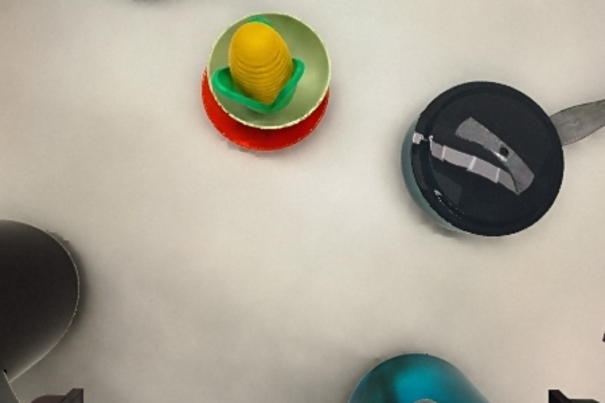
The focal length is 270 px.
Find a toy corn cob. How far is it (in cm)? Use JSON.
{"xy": [265, 59], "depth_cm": 14.3}
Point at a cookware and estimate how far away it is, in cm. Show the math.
Location: (504, 164)
Edge pixels: (430, 102), (544, 216)
Span in pixels = sqrt((544 - 430)^2 + (216 - 102)^2) = 161 px
Actual span ≈ 11.4 cm
Depth = focal length * actual span / span in pixels = 270 * 11.4 / 161 = 19.1 cm
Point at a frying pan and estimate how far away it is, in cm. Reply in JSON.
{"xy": [593, 118], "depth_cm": 20.6}
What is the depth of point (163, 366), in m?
0.20
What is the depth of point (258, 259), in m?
0.21
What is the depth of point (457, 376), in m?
0.18
